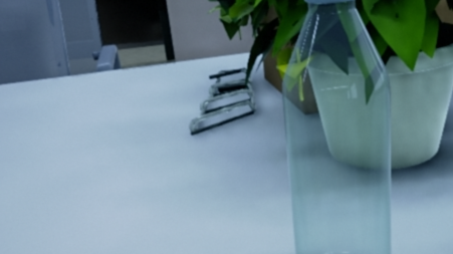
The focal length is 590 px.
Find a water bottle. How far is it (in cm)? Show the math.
Location: (349, 212)
Opposite edges: (287, 158), (390, 150)
Apparent size = √((390 − 287)² + (158 − 150)²) = 103 px
Real size ≈ 6.5 cm
Depth = focal length × real size / apparent size = 590 × 6.5 / 103 = 37.2 cm
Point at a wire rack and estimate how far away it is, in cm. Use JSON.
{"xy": [234, 88], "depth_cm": 89.7}
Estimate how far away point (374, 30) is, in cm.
47.2
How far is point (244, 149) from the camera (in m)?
0.685
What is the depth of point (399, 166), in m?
0.592
